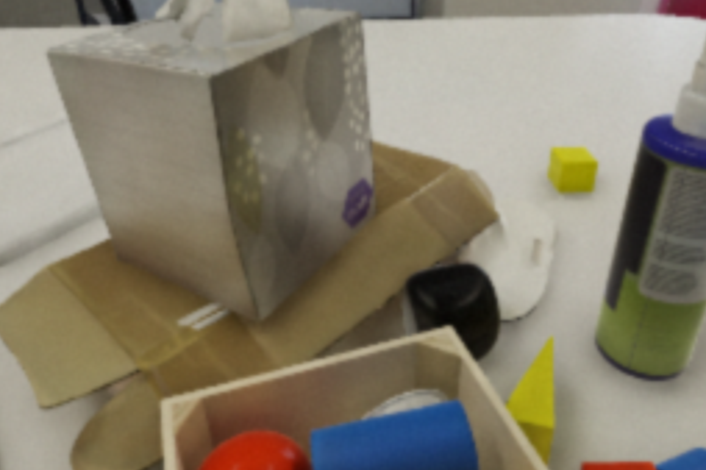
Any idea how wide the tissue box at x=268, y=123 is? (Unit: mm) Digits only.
172
